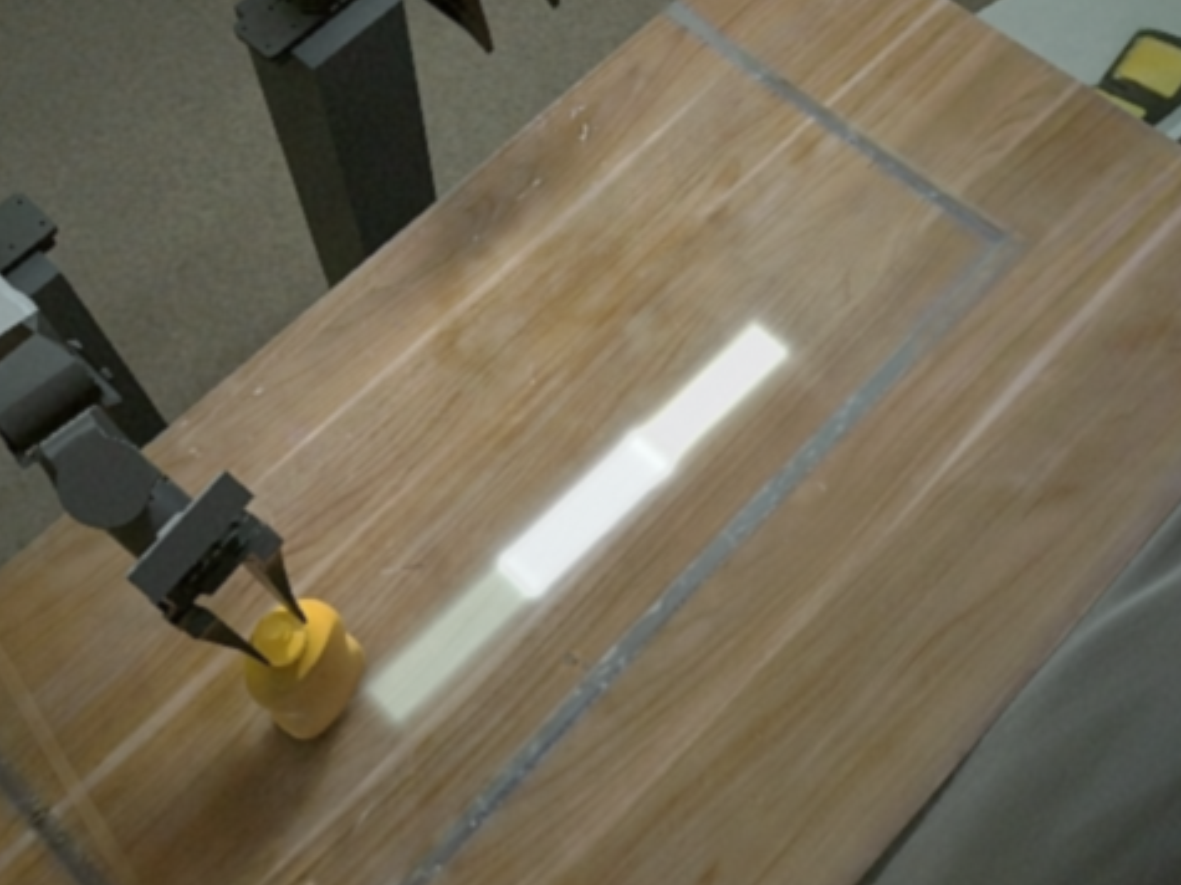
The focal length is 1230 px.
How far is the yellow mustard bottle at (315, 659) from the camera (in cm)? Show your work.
True size ≈ 8.9 cm
Endpoints: (267, 710), (345, 629)
Apparent size = √((345 − 267)² + (710 − 629)²) = 112 px
Depth = focal length × true size / apparent size = 1230 × 8.9 / 112 = 97.7 cm
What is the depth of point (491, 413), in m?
1.19
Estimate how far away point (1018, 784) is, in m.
0.75
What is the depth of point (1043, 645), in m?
1.07
